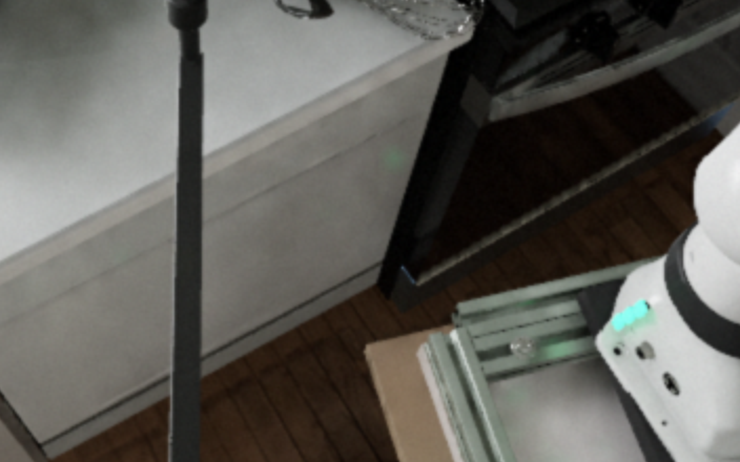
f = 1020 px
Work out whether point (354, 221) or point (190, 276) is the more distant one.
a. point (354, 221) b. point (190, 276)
a
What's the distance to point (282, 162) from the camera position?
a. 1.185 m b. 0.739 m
a
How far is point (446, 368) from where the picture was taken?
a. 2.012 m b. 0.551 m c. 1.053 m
c
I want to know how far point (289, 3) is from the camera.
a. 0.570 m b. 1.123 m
b
